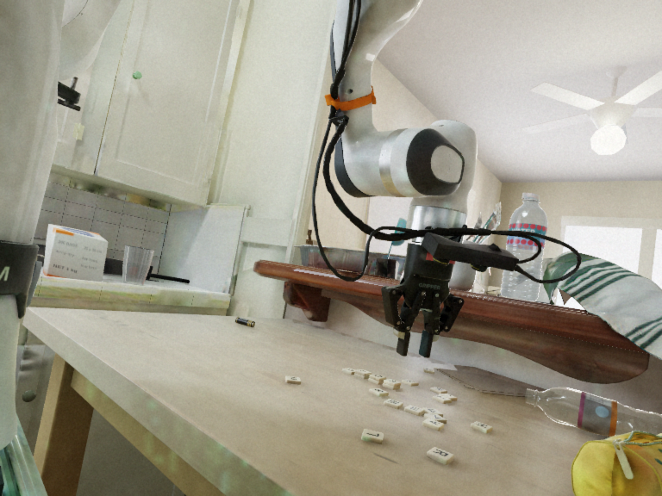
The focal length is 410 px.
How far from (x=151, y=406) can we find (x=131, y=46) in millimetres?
1345

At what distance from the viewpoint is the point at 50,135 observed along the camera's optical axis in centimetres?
29.0

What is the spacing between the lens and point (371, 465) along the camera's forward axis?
0.322m

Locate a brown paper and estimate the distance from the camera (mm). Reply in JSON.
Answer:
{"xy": [499, 385], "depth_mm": 716}

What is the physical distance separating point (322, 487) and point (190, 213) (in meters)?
1.586

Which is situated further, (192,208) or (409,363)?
(192,208)

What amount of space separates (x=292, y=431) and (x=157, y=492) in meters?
1.289

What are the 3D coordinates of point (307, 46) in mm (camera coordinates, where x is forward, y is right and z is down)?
(1449, -84, -715)

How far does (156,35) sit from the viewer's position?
55.50 inches

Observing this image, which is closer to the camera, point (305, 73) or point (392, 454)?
point (392, 454)

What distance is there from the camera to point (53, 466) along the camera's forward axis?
67.4cm

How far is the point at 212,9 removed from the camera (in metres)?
1.560

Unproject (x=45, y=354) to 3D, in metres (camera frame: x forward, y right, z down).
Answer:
(1.060, -0.739, 0.275)

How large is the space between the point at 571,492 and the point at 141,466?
4.391 ft

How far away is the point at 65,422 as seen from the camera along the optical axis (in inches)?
26.86

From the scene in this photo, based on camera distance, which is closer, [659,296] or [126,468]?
[659,296]

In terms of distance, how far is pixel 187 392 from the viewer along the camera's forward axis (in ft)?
1.374

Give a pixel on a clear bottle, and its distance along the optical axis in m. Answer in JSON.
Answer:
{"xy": [571, 406], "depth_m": 0.524}

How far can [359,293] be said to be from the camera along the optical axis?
919 millimetres
